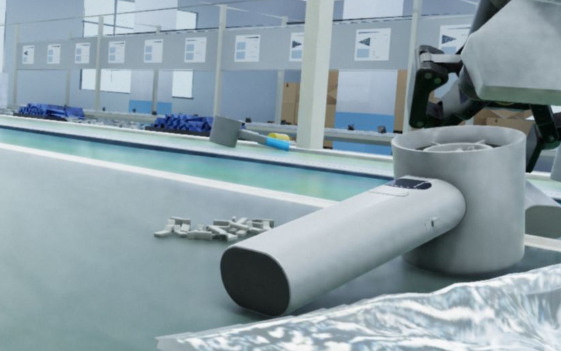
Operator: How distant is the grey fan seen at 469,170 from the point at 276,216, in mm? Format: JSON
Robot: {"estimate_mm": 175}
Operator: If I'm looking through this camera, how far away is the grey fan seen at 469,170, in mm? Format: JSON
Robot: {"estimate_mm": 313}
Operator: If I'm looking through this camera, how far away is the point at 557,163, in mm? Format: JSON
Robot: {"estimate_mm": 1013}
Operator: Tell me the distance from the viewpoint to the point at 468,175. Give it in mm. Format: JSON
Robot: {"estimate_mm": 314}
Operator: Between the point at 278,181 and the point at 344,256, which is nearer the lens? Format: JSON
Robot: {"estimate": "point at 344,256"}
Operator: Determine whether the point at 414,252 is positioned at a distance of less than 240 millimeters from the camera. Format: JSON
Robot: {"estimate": false}
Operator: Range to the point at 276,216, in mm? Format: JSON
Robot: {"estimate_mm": 467}
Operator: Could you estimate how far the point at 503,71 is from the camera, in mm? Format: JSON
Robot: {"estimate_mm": 431}
